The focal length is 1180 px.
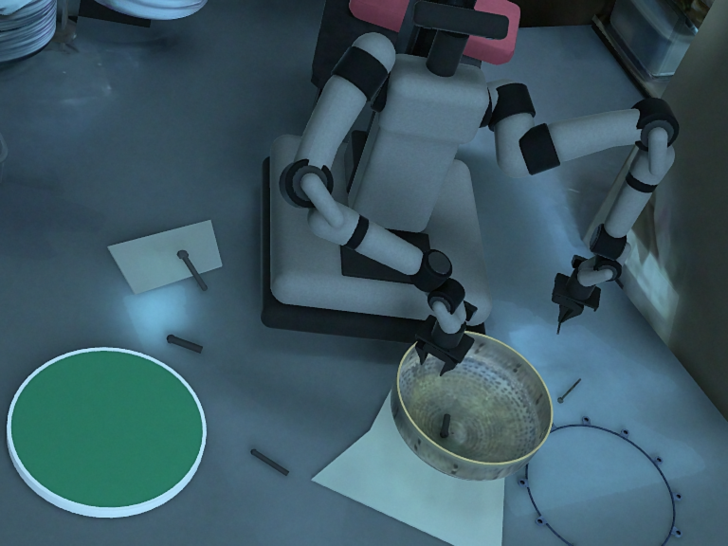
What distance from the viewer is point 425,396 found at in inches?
97.96

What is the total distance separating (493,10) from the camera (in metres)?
2.829

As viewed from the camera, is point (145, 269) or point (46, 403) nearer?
point (46, 403)

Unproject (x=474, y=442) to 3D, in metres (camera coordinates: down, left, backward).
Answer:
(0.353, -0.230, -2.467)

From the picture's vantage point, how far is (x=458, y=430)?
2.484 metres

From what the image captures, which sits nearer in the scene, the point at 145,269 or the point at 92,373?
the point at 92,373

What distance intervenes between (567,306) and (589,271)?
10.4cm

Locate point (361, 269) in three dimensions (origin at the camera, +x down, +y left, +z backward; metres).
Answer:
(-0.007, 0.005, -2.436)

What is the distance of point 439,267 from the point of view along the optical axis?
215.8cm

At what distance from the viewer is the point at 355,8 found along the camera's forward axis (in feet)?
8.971

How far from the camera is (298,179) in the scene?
2082 mm

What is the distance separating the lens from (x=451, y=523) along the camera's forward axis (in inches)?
91.74

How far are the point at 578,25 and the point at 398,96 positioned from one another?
164.2 centimetres

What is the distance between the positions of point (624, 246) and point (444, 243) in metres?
0.385

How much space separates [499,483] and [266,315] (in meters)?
0.589

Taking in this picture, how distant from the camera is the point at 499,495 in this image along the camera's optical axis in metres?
2.404
